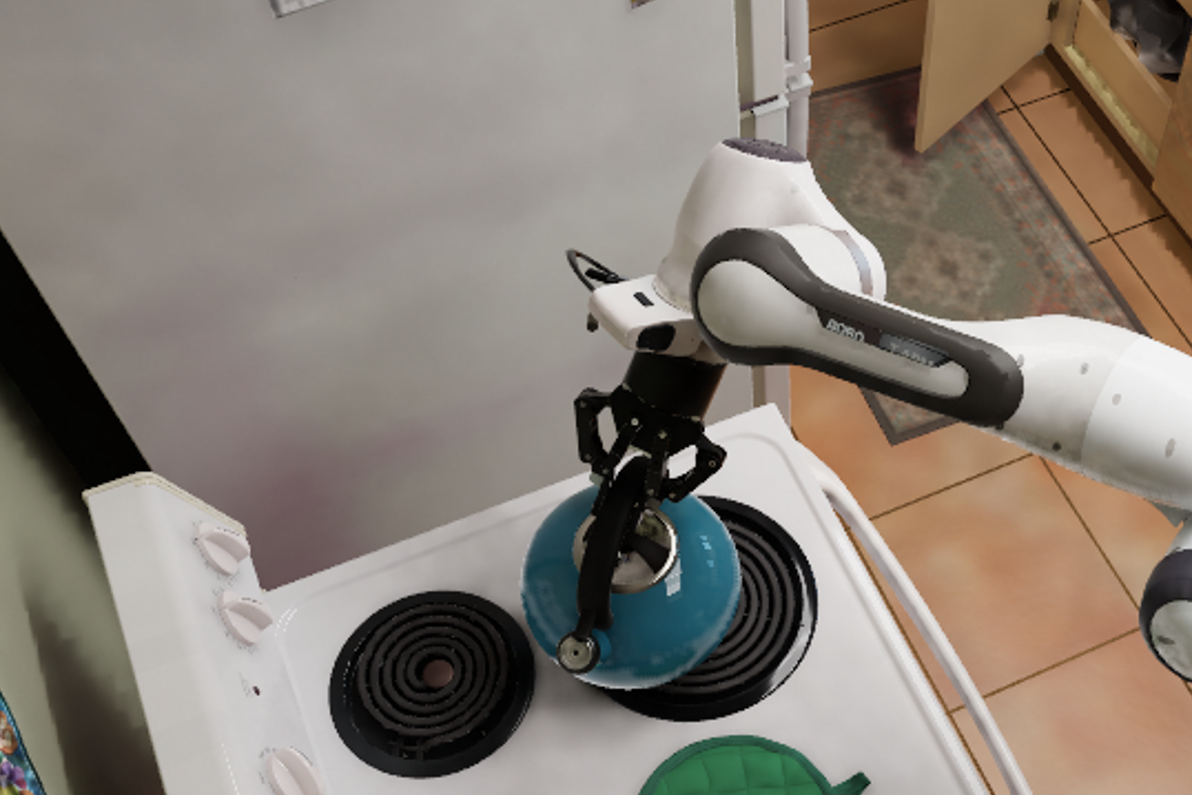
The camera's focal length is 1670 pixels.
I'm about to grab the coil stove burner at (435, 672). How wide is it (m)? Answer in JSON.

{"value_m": 0.14}

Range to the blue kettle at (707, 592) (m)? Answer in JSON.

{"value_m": 1.50}

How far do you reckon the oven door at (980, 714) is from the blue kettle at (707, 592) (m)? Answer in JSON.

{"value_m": 0.33}

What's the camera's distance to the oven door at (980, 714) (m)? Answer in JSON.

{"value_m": 1.64}

